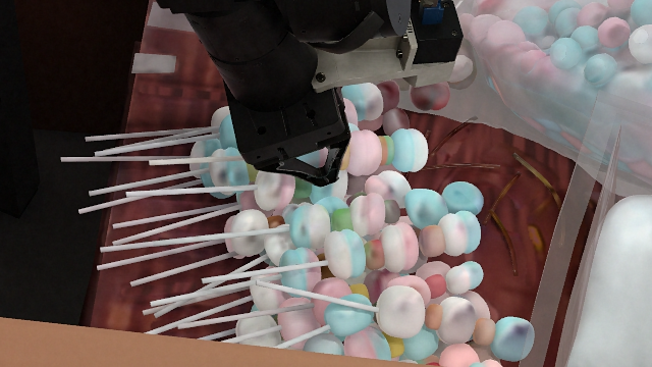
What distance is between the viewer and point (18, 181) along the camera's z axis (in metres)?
2.28

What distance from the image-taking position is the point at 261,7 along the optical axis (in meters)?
1.28

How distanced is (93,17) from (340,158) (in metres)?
0.86

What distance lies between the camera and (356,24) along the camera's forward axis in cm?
126.1

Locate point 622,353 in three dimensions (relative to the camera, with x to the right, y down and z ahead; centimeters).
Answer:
(18.4, 10.5, 140.8)

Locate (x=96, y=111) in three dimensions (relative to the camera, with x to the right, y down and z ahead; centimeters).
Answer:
(-23.7, -7.4, 234.8)

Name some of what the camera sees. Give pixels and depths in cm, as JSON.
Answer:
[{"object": "clear tub", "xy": [560, 259], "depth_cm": 136.0}]

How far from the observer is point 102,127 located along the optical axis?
237.2 centimetres

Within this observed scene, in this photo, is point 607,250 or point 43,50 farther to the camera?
point 43,50

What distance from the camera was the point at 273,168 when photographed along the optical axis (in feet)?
4.58

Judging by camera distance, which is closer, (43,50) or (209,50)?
(209,50)

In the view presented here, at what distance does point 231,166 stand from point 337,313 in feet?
0.52

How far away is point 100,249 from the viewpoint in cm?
144.7

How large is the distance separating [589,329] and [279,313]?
0.19 m

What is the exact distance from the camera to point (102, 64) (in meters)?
2.28

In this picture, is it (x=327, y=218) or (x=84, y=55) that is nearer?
(x=327, y=218)

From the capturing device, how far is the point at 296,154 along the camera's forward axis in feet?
4.45
